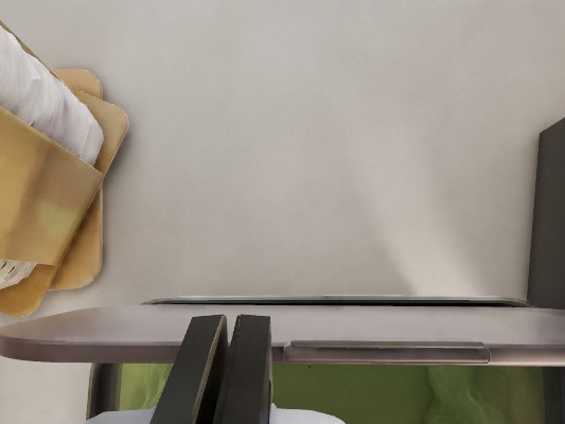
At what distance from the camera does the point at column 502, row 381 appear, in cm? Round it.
The camera is 30 cm from the point at column 502, row 381.
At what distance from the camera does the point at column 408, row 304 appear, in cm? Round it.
The camera is 25 cm from the point at column 408, row 304.
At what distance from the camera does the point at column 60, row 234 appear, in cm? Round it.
The camera is 43 cm from the point at column 60, row 234.
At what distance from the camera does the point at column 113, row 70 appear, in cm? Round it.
The camera is 50 cm from the point at column 113, row 70.
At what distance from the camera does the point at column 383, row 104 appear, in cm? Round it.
The camera is 50 cm from the point at column 383, row 104.
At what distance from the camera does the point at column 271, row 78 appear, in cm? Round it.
The camera is 50 cm from the point at column 271, row 78.
